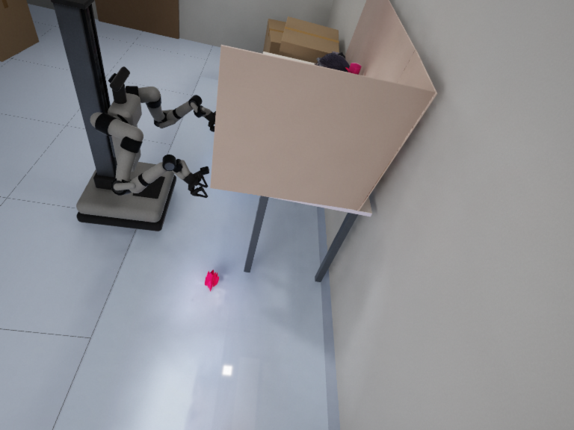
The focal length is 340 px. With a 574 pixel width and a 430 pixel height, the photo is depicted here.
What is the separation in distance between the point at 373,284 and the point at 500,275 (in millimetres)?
745

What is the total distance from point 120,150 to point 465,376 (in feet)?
5.446

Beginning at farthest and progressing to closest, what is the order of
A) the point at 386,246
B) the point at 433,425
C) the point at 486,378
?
the point at 386,246 > the point at 433,425 > the point at 486,378

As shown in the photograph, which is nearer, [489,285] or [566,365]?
[566,365]

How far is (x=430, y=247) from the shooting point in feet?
3.771

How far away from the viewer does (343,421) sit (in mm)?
1638

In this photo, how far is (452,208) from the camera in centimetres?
106.7

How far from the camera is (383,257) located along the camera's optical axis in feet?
4.887

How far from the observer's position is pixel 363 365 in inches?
59.72

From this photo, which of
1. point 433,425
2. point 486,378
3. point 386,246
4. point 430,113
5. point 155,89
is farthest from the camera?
point 155,89

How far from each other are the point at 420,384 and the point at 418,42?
1361 millimetres

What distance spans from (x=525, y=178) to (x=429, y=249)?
0.410 m

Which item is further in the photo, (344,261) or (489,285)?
(344,261)

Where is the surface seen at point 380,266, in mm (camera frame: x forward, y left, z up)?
(1513, -413, -227)

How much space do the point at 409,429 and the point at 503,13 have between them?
1298 millimetres

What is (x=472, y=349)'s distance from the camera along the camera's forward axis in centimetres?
88.9

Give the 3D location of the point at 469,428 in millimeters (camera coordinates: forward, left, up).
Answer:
(856, -458, -537)

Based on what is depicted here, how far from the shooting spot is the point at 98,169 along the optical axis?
78.61 inches

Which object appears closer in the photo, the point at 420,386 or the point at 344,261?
the point at 420,386

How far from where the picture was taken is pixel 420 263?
1.196m

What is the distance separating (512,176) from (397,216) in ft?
1.949

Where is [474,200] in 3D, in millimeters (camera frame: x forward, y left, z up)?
(971, -535, 41)

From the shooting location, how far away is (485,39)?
1.041 metres
